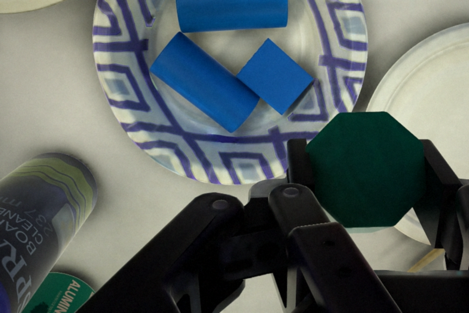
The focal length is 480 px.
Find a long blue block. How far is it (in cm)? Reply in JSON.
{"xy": [201, 75], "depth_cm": 26.8}
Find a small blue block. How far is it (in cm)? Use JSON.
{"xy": [283, 75], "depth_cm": 28.1}
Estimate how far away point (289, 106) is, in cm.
28.7
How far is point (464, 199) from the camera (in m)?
0.124
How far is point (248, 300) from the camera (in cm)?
34.8
